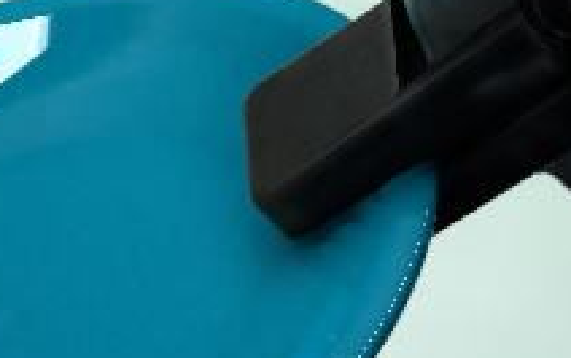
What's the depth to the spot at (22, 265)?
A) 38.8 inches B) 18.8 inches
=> B) 18.8 inches
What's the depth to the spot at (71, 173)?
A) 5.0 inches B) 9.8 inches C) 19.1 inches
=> C) 19.1 inches
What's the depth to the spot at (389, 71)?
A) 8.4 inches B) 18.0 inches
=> B) 18.0 inches
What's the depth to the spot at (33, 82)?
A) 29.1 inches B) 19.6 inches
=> B) 19.6 inches
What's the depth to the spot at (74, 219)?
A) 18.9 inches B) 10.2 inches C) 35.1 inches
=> A) 18.9 inches
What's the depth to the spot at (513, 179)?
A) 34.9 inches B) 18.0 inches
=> B) 18.0 inches
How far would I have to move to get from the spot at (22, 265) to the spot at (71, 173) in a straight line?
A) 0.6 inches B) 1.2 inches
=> A) 0.6 inches
